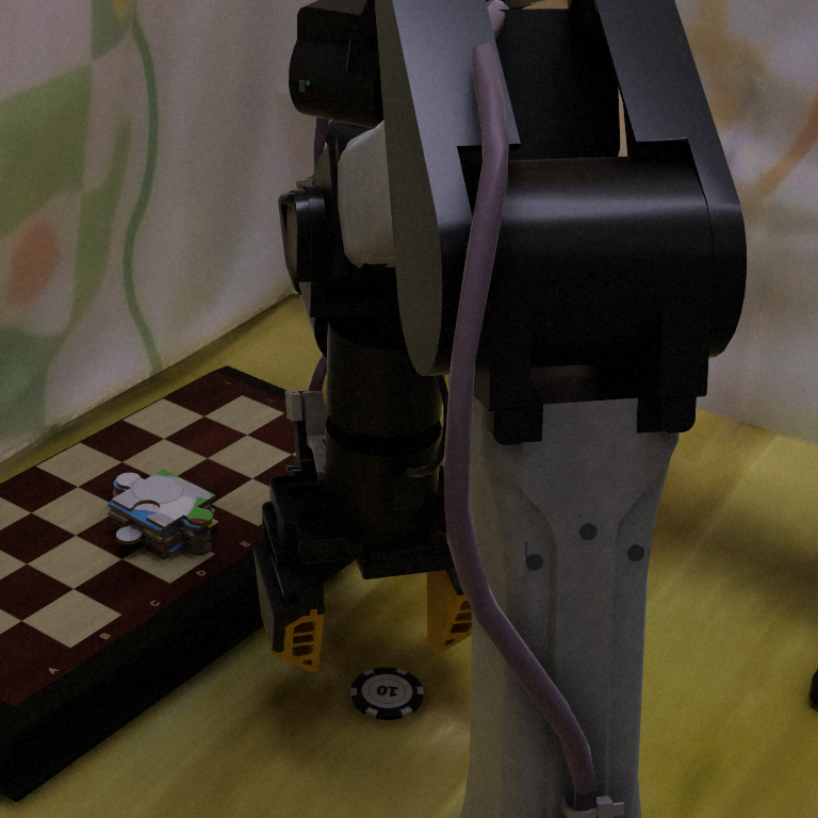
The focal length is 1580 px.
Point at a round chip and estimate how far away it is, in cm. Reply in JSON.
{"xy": [405, 691], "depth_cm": 85.9}
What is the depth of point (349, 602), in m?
0.930
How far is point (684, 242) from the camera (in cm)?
44.8
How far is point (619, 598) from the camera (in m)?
0.480
